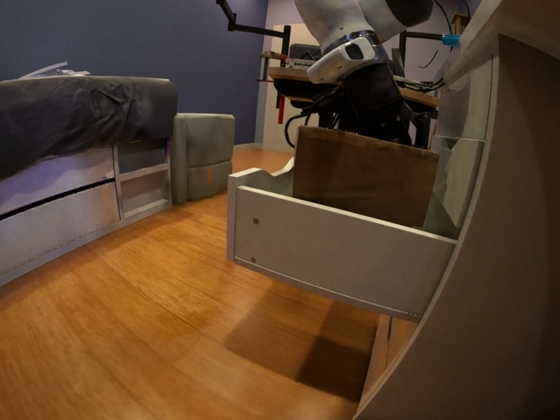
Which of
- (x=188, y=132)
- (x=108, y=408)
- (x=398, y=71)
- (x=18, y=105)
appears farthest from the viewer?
(x=188, y=132)

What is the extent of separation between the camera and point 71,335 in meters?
0.476

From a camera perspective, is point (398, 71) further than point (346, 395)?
Yes

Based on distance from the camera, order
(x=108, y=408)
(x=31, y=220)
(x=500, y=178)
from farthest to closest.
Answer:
(x=31, y=220)
(x=108, y=408)
(x=500, y=178)

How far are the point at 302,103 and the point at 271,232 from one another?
1619mm

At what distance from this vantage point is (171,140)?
1294 millimetres

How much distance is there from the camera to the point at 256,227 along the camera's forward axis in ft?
1.175

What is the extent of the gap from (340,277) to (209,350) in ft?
1.488

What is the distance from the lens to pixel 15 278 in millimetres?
567

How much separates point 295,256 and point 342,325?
48.7 cm

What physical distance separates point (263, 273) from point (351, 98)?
0.289 metres

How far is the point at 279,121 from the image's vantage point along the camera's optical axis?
2.817 ft

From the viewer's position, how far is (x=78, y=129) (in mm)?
744

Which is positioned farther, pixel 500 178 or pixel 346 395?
pixel 346 395

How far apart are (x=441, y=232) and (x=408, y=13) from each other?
1.567ft

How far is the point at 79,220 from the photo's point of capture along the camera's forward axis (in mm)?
865

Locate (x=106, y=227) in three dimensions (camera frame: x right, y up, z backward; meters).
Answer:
(-0.846, -0.084, -1.017)

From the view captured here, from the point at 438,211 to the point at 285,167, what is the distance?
37.5 centimetres

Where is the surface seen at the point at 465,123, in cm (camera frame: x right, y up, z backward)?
(25.6, 12.0, -26.4)

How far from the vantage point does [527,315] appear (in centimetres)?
19.1

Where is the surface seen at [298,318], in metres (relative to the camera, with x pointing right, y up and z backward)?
(0.058, -0.332, -0.718)

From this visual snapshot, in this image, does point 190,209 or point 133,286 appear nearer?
point 133,286

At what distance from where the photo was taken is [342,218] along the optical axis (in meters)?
0.299
